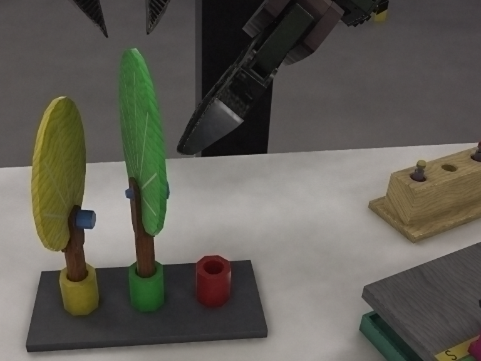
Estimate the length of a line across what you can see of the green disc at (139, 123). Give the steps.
Actual size ≈ 14.2 cm
Edge pixels: (129, 48), (156, 234)
Size in the image = √((156 - 129)² + (234 - 48)²) = 188 px
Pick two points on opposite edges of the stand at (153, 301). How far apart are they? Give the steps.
Actual size ≈ 22.0 cm
Edge pixels: (33, 309), (259, 295)
Size in the image = √((259 - 33)² + (309 - 295)²) = 226 px
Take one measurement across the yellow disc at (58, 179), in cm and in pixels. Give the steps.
Actual size ≈ 12.2 cm
Edge pixels: (54, 251), (63, 96)
Size in the image = √((63 - 54)² + (251 - 96)²) = 155 px
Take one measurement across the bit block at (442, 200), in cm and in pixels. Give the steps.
Actual size ≈ 8.3 cm
Edge pixels: (428, 161), (453, 228)
Size in the image = √((453 - 428)² + (228 - 161)²) = 72 px
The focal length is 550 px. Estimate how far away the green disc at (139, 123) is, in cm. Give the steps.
Depth = focal length · actual size / size in the image = 550 · 14.2 / 188 = 41.5 cm
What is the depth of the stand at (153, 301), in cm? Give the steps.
Depth = focal length · actual size / size in the image = 550 · 22.0 / 226 = 53.5 cm
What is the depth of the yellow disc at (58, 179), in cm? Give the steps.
Depth = focal length · actual size / size in the image = 550 · 12.2 / 155 = 43.3 cm
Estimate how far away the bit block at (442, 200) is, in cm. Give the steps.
Depth = focal length · actual size / size in the image = 550 · 8.3 / 72 = 63.4 cm
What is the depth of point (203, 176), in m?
0.73
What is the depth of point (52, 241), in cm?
42.5
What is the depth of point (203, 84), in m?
1.12
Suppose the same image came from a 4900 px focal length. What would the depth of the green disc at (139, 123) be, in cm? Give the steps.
Depth = focal length · actual size / size in the image = 4900 · 14.2 / 188 = 370.1 cm
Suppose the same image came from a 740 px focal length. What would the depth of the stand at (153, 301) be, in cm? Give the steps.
Depth = focal length · actual size / size in the image = 740 · 22.0 / 226 = 72.0 cm
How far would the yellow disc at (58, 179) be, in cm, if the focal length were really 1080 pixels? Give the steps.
Depth = focal length · actual size / size in the image = 1080 · 12.2 / 155 = 85.0 cm
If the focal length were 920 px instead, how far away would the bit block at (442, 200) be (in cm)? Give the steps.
Depth = focal length · actual size / size in the image = 920 · 8.3 / 72 = 106.1 cm
